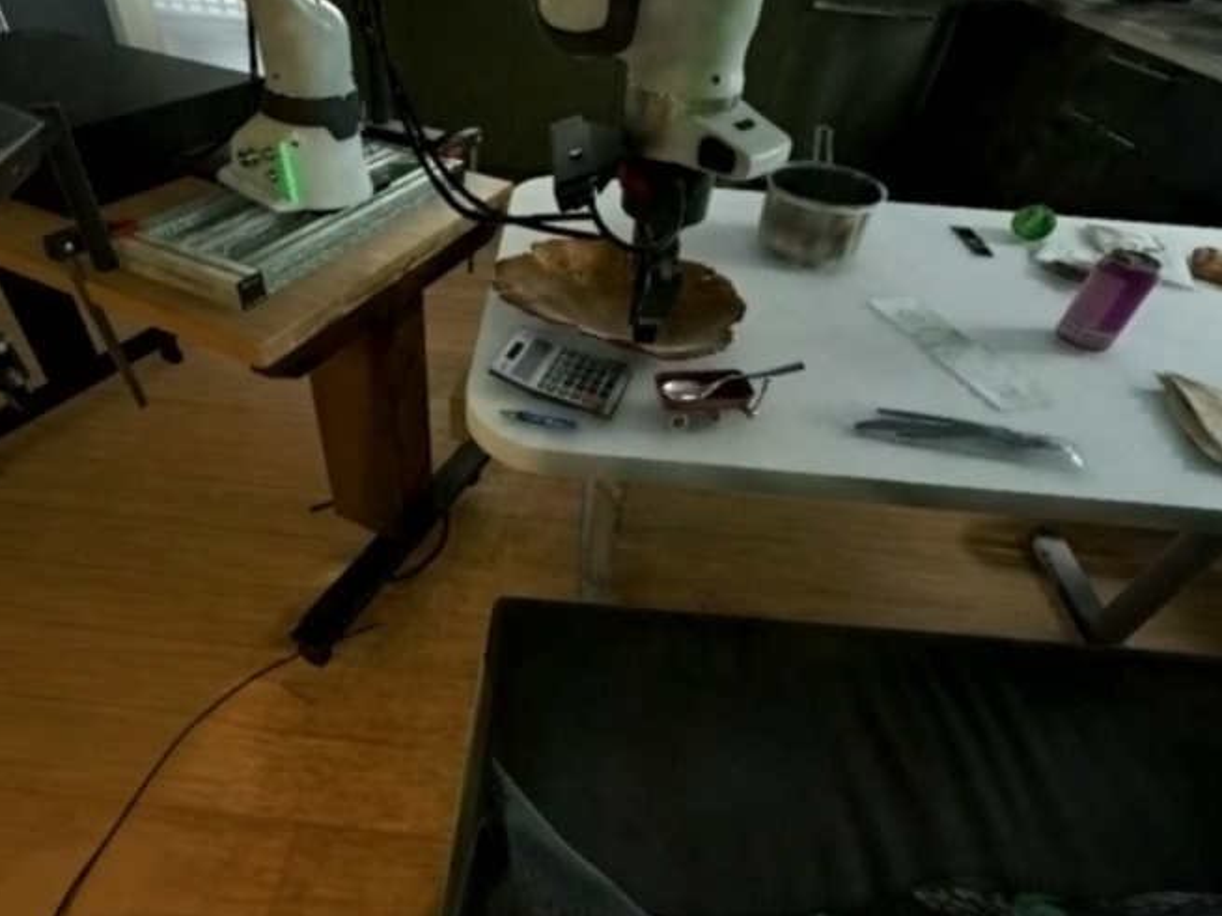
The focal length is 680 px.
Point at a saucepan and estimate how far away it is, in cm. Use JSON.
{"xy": [833, 209], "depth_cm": 95.2}
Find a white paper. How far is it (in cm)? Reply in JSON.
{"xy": [1002, 381], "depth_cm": 82.8}
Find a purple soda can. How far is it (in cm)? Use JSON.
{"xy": [1099, 327], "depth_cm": 86.5}
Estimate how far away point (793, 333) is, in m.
0.887
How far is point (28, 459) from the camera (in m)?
1.633
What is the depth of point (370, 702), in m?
1.233
